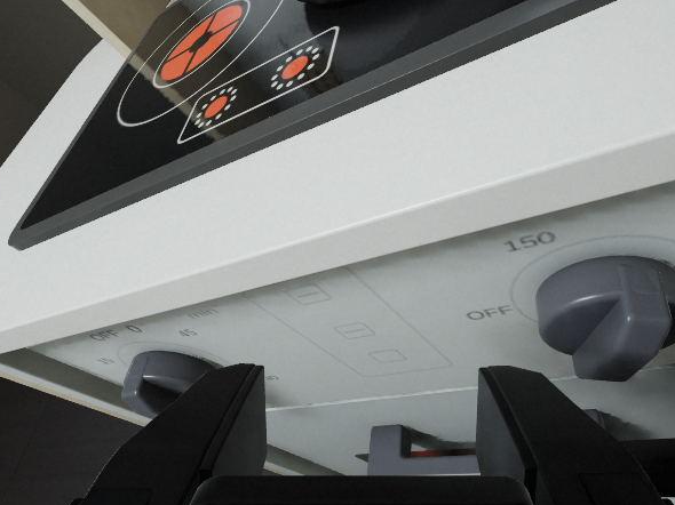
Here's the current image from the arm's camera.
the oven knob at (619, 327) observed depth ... 11.9 cm
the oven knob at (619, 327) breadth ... 3.9 cm
